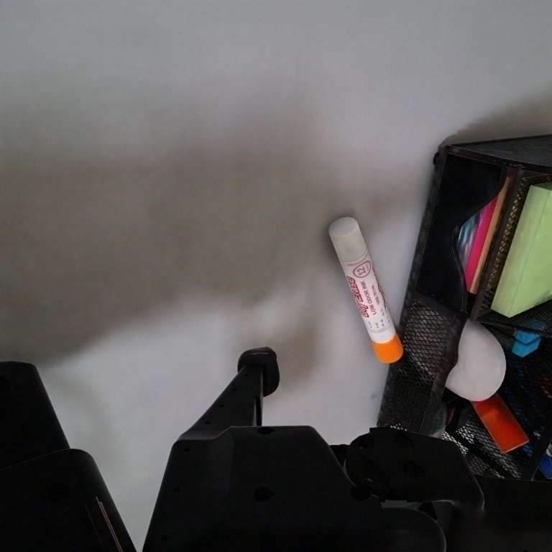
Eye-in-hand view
Query: Give the depth of the black mesh organizer at pixel x=479, y=179 relative to the camera. Tell me briefly.
Result: Somewhere near 242 mm.
Query: Give the depth of the orange capped white marker at pixel x=384, y=329 relative to the camera. Tell me briefly.
Result: Somewhere near 272 mm.
Query: Give the depth of the spot at pixel x=305, y=287 relative to the camera. Tell me briefly.
Result: Somewhere near 242 mm.
Query: Give the depth of the spot at pixel x=402, y=302 relative to the camera. Tell me briefly.
Result: Somewhere near 303 mm.
Query: Give the depth of the spot at pixel x=195, y=390 relative to the camera. Tell me briefly.
Result: Somewhere near 226 mm.
Query: Give the depth of the spot at pixel x=274, y=539 relative to the camera. Tell me briefly.
Result: Somewhere near 91 mm.
